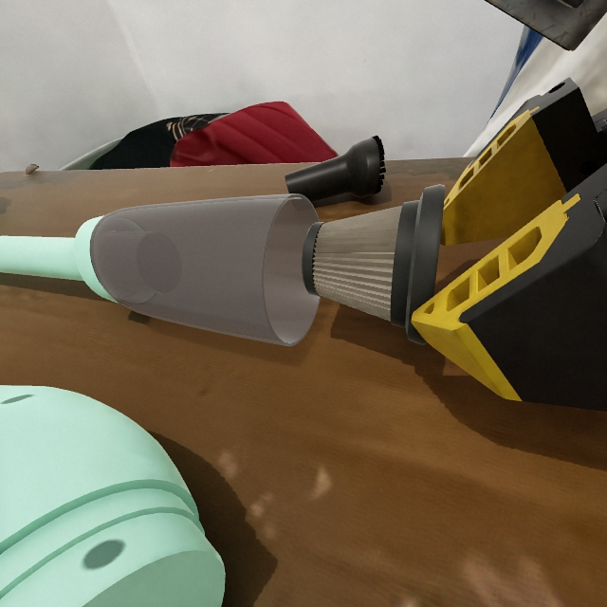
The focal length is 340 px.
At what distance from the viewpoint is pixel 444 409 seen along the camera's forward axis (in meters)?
0.156

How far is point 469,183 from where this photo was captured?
0.523 feet

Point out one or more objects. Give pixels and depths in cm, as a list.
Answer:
- smoky clear dust cup (131, 252): 18.0 cm
- black brush nozzle (312, 184): 31.1 cm
- beige pleated filter (377, 251): 14.2 cm

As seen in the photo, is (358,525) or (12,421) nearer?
(12,421)

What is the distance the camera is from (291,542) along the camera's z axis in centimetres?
12.6

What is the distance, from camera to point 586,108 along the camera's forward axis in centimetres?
12.9

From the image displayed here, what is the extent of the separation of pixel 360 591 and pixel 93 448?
0.320ft

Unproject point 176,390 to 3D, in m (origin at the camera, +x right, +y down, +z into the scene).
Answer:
(-0.071, 0.048, 0.188)

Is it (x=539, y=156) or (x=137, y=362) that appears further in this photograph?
(x=137, y=362)

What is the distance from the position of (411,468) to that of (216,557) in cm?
8.3

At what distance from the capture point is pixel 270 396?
0.175m

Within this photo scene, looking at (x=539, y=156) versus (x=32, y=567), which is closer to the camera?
(x=32, y=567)

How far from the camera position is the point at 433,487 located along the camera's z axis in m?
0.133

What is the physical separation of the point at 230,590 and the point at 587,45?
46.2cm

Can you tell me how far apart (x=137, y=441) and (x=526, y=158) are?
0.187m

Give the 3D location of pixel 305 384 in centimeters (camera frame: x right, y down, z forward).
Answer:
(0.1, 4.3, 17.8)

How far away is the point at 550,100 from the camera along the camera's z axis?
13.5 centimetres

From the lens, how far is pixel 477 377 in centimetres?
11.3
